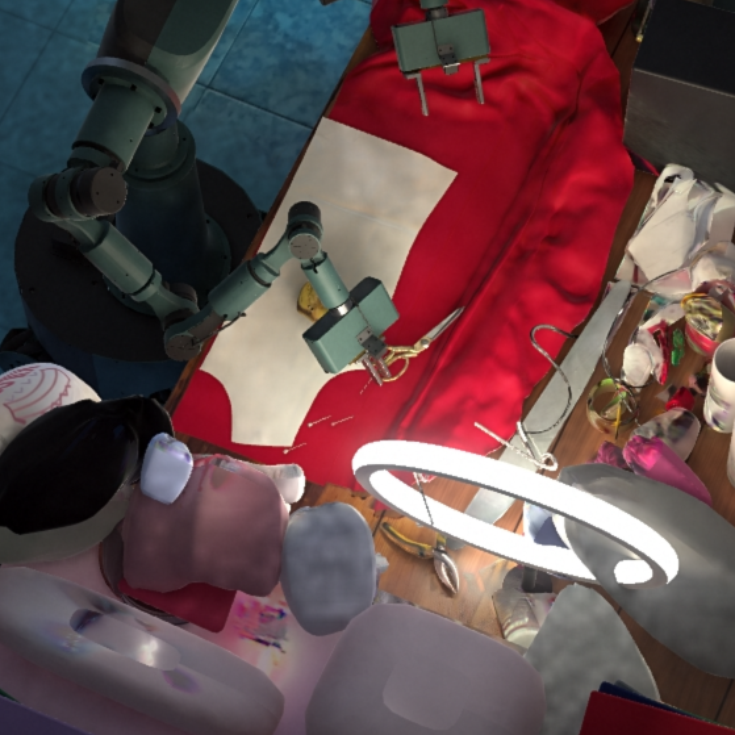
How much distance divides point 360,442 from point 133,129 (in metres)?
0.64

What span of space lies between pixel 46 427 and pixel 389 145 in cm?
94.7

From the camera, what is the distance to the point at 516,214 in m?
4.62

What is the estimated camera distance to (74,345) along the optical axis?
202.77 inches

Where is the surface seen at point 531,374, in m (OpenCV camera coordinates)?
(0.271, 0.011, 4.472)

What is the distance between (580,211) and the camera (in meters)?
4.59

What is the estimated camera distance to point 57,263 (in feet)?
17.16

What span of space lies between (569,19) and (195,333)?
895 millimetres

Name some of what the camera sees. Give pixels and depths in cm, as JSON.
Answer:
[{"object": "dusty pink cloth", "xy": [238, 510], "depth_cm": 402.6}, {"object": "gold handled scissors", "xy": [413, 351], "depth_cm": 445.6}]

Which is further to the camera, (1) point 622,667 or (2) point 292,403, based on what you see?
(2) point 292,403

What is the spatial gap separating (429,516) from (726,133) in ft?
2.78

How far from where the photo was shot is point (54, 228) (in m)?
5.27

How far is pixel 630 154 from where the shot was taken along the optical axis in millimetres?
4630

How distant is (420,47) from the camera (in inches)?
177.28

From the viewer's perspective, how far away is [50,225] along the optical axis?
5.27 meters

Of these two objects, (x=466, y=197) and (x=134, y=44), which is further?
(x=466, y=197)

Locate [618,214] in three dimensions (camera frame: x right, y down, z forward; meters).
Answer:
(0.423, -0.257, 4.575)
